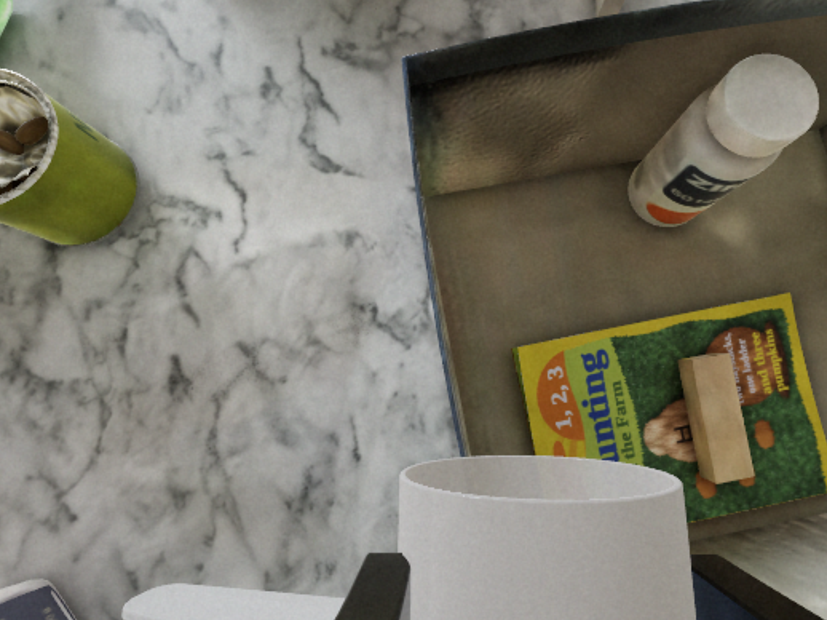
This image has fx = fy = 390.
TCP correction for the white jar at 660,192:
Right by 11.8 centimetres, up by 15.9 centimetres.
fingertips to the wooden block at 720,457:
22.9 centimetres.
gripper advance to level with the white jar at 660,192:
16.5 centimetres.
